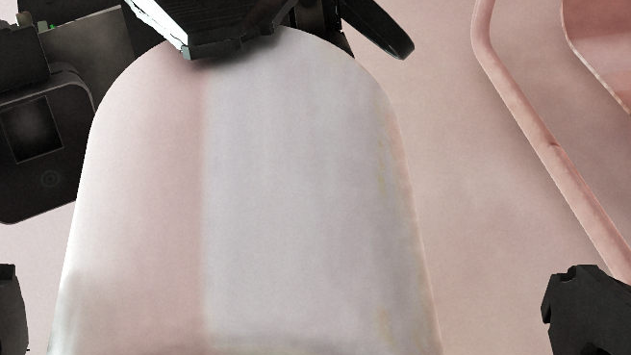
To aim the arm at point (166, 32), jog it 2.4 centimetres left and 3.0 centimetres up.
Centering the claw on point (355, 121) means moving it 1.3 centimetres right and 2.1 centimetres up.
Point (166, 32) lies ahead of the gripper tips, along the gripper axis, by 4.5 centimetres.
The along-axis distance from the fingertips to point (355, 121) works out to 2.2 centimetres.
